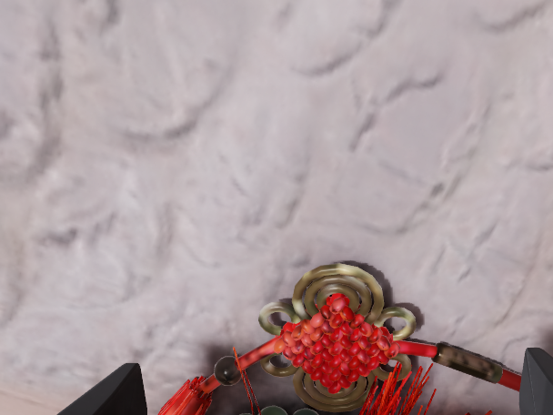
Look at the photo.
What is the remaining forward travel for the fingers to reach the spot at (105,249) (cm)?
2.4 centimetres

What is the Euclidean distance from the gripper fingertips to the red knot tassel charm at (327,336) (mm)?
18 millimetres

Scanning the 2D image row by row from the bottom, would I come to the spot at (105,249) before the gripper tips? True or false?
false

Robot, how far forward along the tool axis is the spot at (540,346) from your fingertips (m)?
0.025 metres

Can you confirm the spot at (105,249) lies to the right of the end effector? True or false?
false

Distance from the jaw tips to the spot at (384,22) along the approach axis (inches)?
0.9 inches

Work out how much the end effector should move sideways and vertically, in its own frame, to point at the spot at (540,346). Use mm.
right: 47 millimetres; down: 11 millimetres

